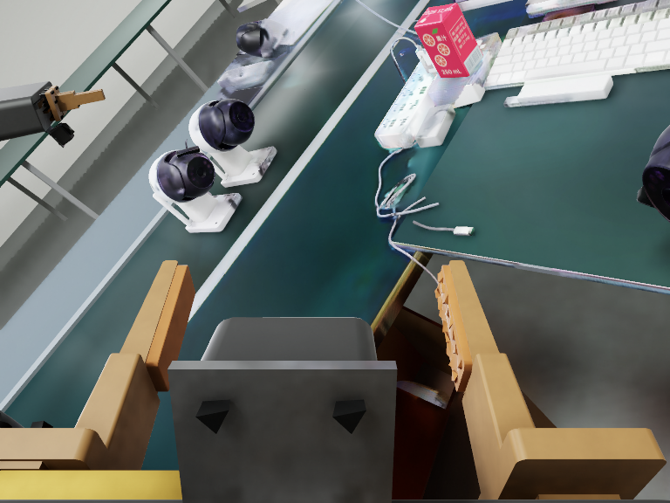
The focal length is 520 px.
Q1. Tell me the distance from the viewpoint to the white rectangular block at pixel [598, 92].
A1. 28.2 inches

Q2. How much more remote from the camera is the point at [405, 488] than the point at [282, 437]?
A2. 28.5 inches

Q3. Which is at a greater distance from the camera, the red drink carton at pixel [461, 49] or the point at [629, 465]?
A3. the red drink carton at pixel [461, 49]

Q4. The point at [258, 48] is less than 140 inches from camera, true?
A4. yes

